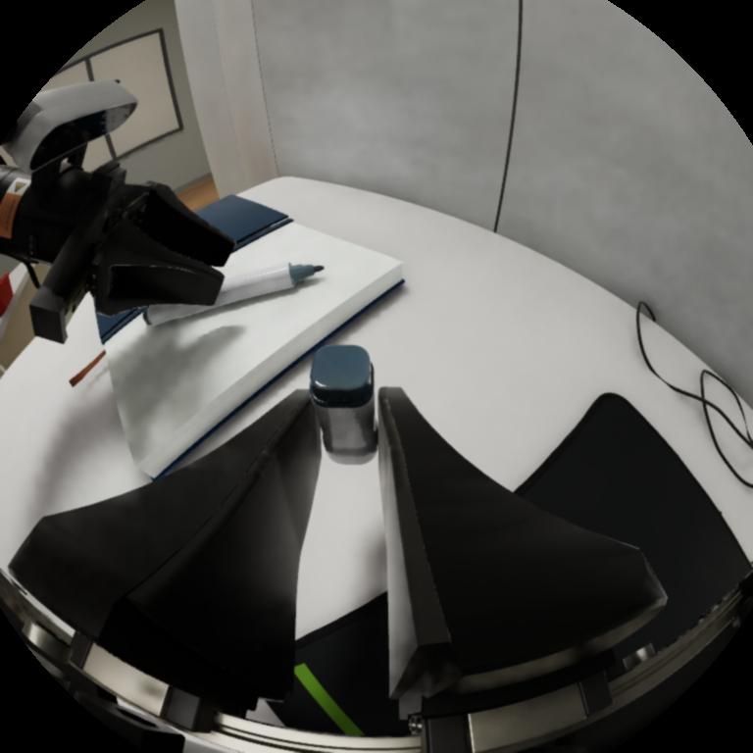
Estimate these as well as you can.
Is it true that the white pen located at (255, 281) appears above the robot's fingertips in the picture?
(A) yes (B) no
(A)
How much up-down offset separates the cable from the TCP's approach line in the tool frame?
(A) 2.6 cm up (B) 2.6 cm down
(B)
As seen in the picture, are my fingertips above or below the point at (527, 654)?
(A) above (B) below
(A)
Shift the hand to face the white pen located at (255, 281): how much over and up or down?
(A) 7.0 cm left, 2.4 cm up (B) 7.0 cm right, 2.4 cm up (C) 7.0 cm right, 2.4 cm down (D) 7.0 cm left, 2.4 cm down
(A)
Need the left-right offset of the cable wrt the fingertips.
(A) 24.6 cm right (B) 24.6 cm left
(A)
